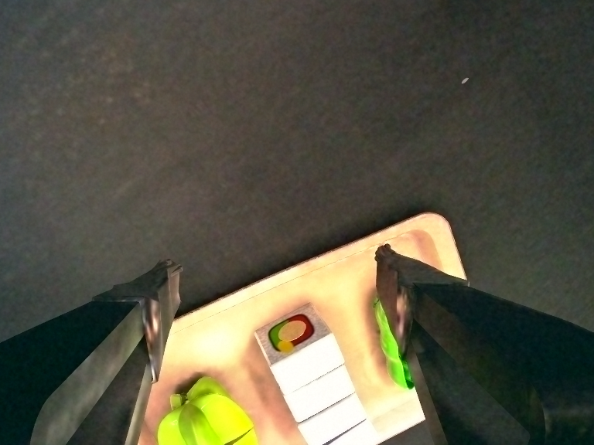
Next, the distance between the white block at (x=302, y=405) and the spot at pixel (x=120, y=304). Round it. 19 cm.
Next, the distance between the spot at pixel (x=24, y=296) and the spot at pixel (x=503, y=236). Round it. 28 cm.
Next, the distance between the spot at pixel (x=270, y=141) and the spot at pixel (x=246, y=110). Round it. 2 cm.
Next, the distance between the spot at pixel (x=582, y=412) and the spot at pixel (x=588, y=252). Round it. 34 cm.
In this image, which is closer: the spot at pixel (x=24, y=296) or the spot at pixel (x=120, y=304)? The spot at pixel (x=120, y=304).
